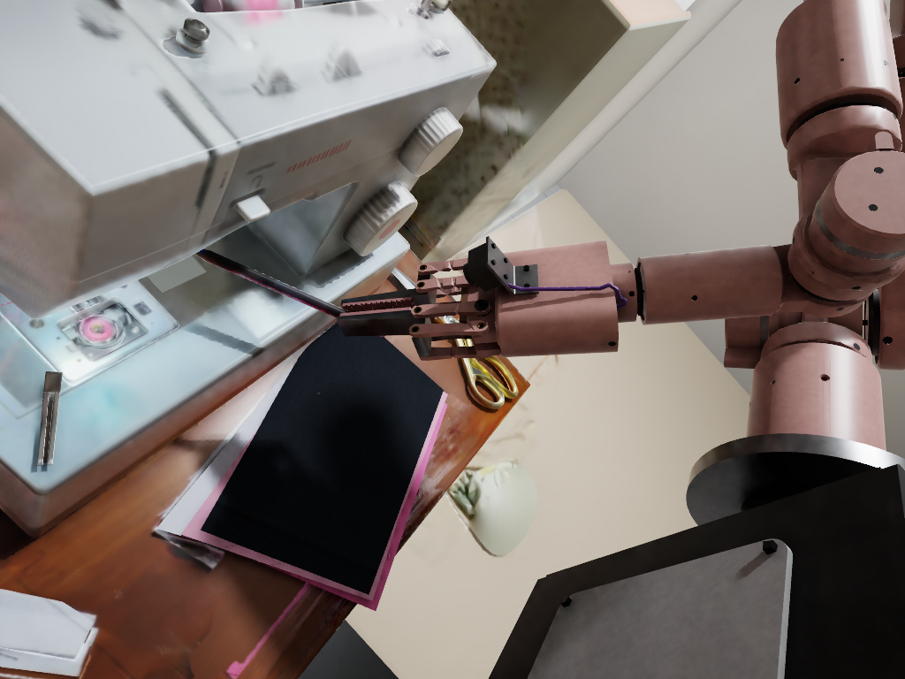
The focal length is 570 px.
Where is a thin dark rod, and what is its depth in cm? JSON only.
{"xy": [292, 292], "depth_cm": 42.6}
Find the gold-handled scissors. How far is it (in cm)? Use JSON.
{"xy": [489, 381], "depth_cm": 69.2}
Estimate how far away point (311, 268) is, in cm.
50.9
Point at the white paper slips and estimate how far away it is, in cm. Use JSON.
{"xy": [32, 618], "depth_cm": 35.9}
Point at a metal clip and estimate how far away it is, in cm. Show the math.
Position in the image: (44, 455)
Edge pixels: (44, 462), (54, 371)
Size in pixels = √((54 − 44)² + (462 − 371)²) = 92 px
Physical size ≈ 5.5 cm
Depth = focal length × physical size / size in pixels = 570 × 5.5 / 92 = 34.1 cm
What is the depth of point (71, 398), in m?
0.356
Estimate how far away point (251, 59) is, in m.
0.297
